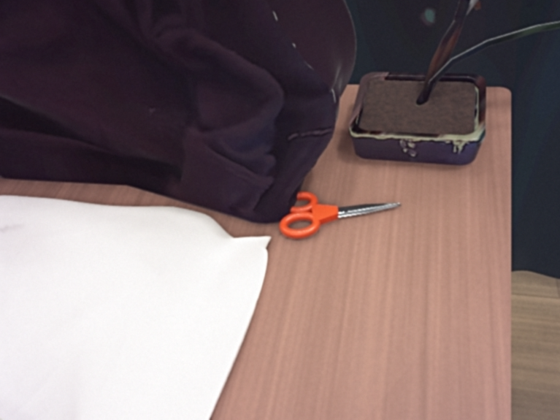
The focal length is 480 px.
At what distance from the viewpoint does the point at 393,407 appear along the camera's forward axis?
0.37 m

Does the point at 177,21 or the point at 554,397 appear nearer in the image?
the point at 177,21

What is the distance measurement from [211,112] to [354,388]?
270 millimetres

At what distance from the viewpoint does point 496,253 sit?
1.436ft

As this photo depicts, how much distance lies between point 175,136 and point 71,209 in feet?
0.50

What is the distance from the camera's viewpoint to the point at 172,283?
46.4cm

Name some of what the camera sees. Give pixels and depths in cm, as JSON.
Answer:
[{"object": "orange handled scissors", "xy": [325, 212], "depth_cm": 48.9}]

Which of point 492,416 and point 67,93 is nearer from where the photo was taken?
point 492,416

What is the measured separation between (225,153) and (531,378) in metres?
0.95

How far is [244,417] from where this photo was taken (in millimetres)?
382

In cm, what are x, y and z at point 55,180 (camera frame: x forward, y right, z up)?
(60.3, -28.2, 3.7)

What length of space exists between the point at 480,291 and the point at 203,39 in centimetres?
32.0

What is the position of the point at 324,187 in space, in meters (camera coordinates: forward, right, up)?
(0.523, 0.048, 0.025)

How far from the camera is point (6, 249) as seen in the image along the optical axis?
20.64 inches

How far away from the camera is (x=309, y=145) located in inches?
17.96

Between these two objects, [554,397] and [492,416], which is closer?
[492,416]

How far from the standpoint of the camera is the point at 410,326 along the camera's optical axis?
406mm

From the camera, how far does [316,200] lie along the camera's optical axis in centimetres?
50.2
